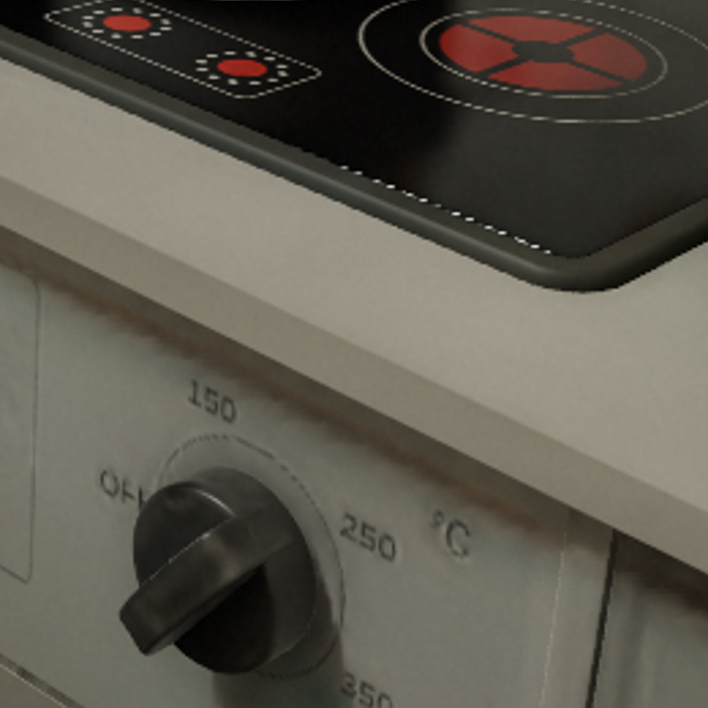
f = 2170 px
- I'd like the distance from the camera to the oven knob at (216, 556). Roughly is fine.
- roughly 42 centimeters
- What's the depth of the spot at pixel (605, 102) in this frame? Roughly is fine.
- roughly 50 centimeters
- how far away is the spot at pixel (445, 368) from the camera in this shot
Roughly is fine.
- roughly 39 centimeters
